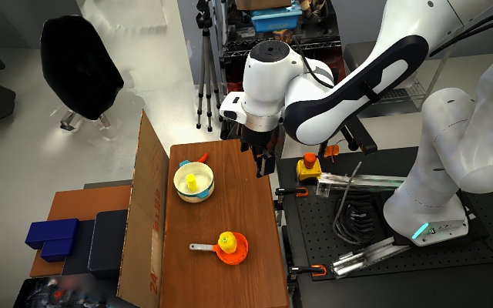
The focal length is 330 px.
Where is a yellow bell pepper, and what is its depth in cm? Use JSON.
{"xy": [228, 242], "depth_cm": 88.8}
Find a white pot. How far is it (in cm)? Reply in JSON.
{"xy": [202, 169], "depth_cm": 108.4}
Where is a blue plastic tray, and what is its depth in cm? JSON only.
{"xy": [279, 20], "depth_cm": 142.1}
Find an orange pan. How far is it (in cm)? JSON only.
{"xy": [238, 256], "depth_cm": 91.8}
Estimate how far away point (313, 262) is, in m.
0.935
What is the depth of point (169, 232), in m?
0.973
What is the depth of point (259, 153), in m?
0.771
